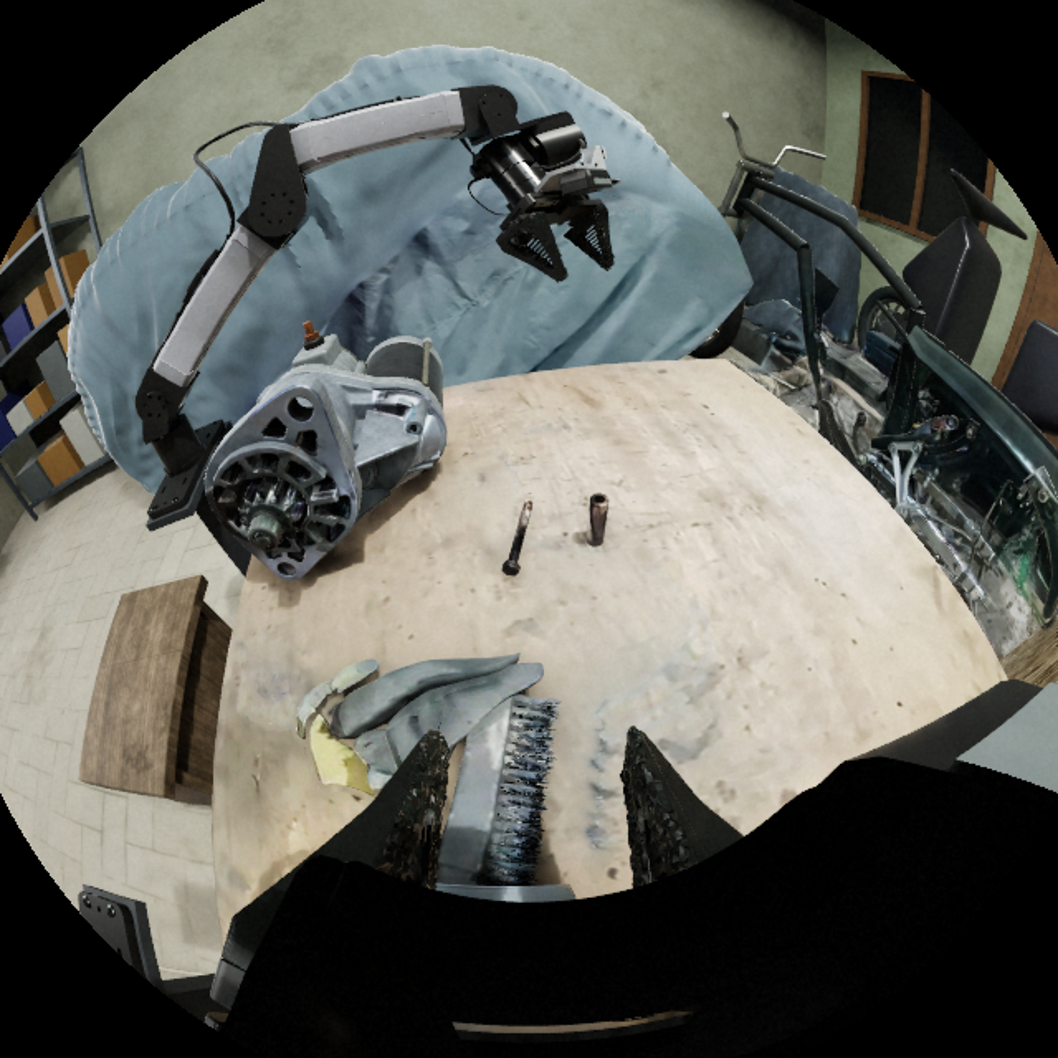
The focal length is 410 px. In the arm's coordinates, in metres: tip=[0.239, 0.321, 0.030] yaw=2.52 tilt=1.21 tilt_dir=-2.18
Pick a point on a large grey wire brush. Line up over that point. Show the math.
Large grey wire brush: at (490, 746)
Going straight down, the gripper lands at: (540, 786)
Offset right in the picture ~ -0.025 m
Offset up in the picture ~ 0.019 m
Picture right, in the arm's axes = (cos(yaw), sin(yaw)) = (cos(2.52), sin(2.52)) = (-0.813, 0.582)
Picture up, in the arm's axes = (-sin(yaw), cos(yaw)) = (-0.582, -0.813)
Move = offset right * picture right + offset up * picture up = -0.025 * (-0.813, 0.582) + 0.019 * (-0.582, -0.813) = (0.009, -0.030) m
Goal = tip + move = (0.239, 0.321) + (0.009, -0.030) = (0.248, 0.291) m
Length of the move = sqrt(0.009**2 + (-0.030)**2) = 0.031 m
Lined up before the move (within 0.02 m)? 0.031 >= 0.02, so no
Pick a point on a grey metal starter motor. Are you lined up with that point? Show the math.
Grey metal starter motor: at (338, 412)
Going straight down, the gripper lands at: (540, 786)
Offset right in the picture ~ -0.140 m
Offset up in the picture ~ 0.218 m
Picture right, in the arm's axes = (cos(yaw), sin(yaw)) = (cos(2.52), sin(2.52)) = (-0.813, 0.582)
Picture up, in the arm's axes = (-sin(yaw), cos(yaw)) = (-0.582, -0.813)
Move = offset right * picture right + offset up * picture up = -0.140 * (-0.813, 0.582) + 0.218 * (-0.582, -0.813) = (-0.013, -0.259) m
Goal = tip + move = (0.239, 0.321) + (-0.013, -0.259) = (0.226, 0.062) m
Length of the move = sqrt((-0.013)**2 + (-0.259)**2) = 0.259 m
Lined up (within 0.02 m)? 0.259 >= 0.02, so no
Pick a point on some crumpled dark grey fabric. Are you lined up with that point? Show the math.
Crumpled dark grey fabric: at (480, 688)
Going straight down, the gripper lands at: (540, 786)
Offset right in the picture ~ -0.031 m
Offset up in the picture ~ 0.049 m
Picture right, in the arm's axes = (cos(yaw), sin(yaw)) = (cos(2.52), sin(2.52)) = (-0.813, 0.582)
Picture up, in the arm's axes = (-sin(yaw), cos(yaw)) = (-0.582, -0.813)
Move = offset right * picture right + offset up * picture up = -0.031 * (-0.813, 0.582) + 0.049 * (-0.582, -0.813) = (-0.003, -0.058) m
Goal = tip + move = (0.239, 0.321) + (-0.003, -0.058) = (0.236, 0.263) m
Length of the move = sqrt((-0.003)**2 + (-0.058)**2) = 0.058 m
Lined up (within 0.02 m)? 0.058 >= 0.02, so no
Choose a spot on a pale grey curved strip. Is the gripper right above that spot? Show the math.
Pale grey curved strip: at (339, 680)
Going straight down, the gripper lands at: (540, 786)
Offset right in the picture ~ -0.126 m
Offset up in the picture ~ 0.059 m
Picture right, in the arm's axes = (cos(yaw), sin(yaw)) = (cos(2.52), sin(2.52)) = (-0.813, 0.582)
Picture up, in the arm's axes = (-sin(yaw), cos(yaw)) = (-0.582, -0.813)
Move = offset right * picture right + offset up * picture up = -0.126 * (-0.813, 0.582) + 0.059 * (-0.582, -0.813) = (0.068, -0.121) m
Goal = tip + move = (0.239, 0.321) + (0.068, -0.121) = (0.307, 0.200) m
Length of the move = sqrt(0.068**2 + (-0.121)**2) = 0.139 m
Lined up (within 0.02 m)? 0.139 >= 0.02, so no
